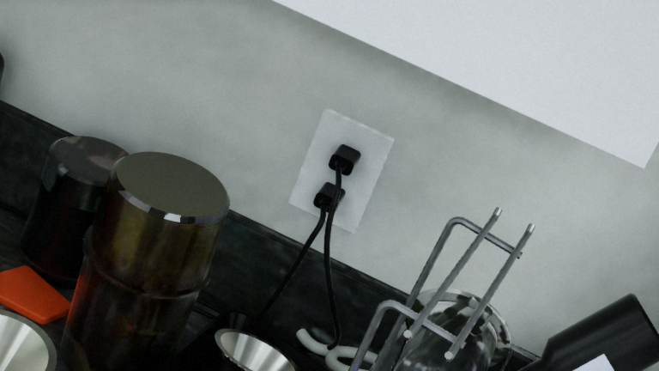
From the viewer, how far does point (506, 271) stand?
890mm

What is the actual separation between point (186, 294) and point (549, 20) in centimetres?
45.6

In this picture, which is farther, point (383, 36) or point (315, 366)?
point (315, 366)

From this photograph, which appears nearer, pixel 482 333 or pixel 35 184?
pixel 482 333

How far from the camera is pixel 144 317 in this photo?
3.682 feet

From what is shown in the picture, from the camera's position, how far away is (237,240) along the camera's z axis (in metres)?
1.299

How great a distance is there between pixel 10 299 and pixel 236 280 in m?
0.235

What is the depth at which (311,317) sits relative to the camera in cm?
131.0

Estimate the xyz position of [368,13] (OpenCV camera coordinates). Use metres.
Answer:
(0.027, -0.117, 0.851)

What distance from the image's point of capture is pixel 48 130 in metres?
1.317

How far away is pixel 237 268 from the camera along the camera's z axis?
1.313m

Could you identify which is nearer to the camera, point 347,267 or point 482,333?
point 482,333

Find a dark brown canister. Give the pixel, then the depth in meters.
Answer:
(129, 319), 1.122 meters

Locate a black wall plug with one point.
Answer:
[341,160]

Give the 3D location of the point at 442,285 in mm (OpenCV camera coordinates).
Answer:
(76, 67, 840)

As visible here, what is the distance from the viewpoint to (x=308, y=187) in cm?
126.9

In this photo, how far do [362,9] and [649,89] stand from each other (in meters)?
0.198

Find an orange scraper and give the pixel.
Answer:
(43, 306)

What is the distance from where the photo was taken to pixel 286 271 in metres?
1.297

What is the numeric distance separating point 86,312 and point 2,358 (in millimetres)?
99
